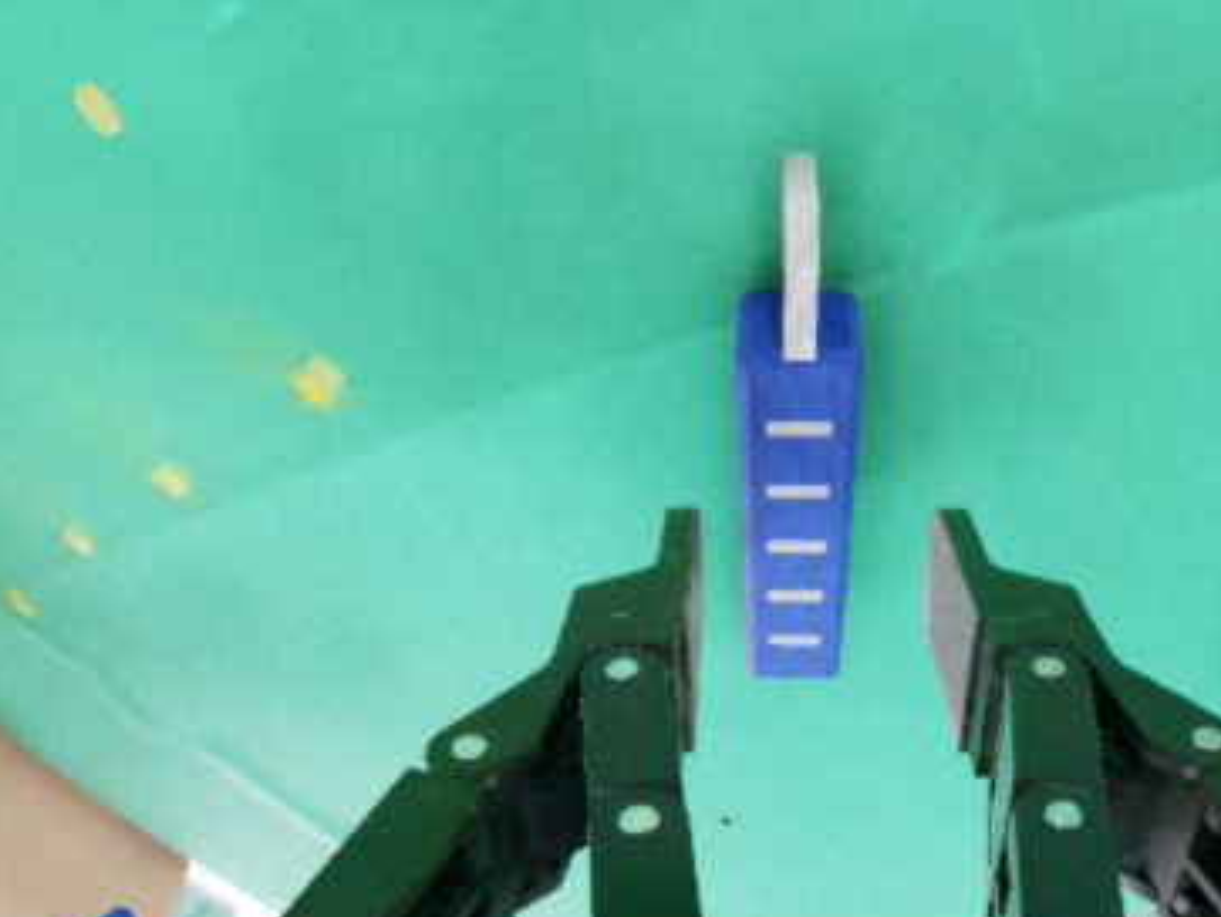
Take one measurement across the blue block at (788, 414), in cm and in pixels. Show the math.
Physical span ≈ 2.0 cm
Opposite edges: (738, 414), (859, 414)
Apparent span = 859 − 738 = 121 px
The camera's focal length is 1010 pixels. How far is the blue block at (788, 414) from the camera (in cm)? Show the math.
Distance from the camera = focal length × physical span ÷ apparent span = 1010 × 2.0 ÷ 121 = 16.7 cm
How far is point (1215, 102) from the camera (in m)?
0.143
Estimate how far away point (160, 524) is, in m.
0.226
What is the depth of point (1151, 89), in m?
0.143
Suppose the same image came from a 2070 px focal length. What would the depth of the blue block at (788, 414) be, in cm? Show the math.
Distance from the camera = focal length × physical span ÷ apparent span = 2070 × 2.0 ÷ 121 = 34.2 cm
